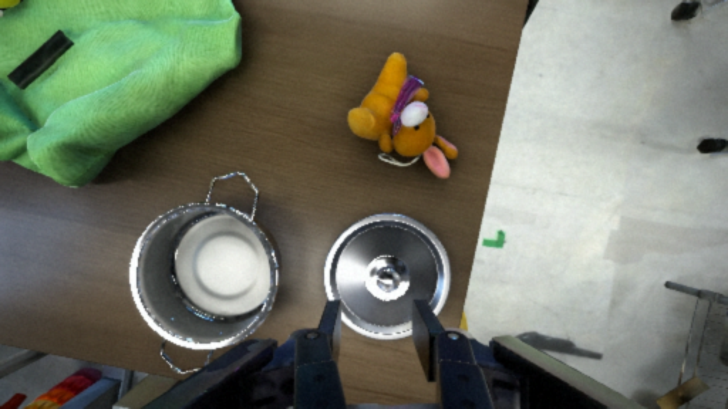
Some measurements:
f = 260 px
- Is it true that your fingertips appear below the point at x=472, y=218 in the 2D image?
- Yes.
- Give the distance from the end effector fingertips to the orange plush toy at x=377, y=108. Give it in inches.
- 5.1 in.
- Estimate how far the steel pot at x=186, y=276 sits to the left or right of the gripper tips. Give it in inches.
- 5.7 in left, roughly.
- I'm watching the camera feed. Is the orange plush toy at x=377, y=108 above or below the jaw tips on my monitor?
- The orange plush toy at x=377, y=108 appears above the jaw tips in the photo.
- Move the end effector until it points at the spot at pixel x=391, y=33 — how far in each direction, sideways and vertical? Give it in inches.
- Needs 0.6 in right and 7.6 in up to point at the spot at pixel x=391, y=33.
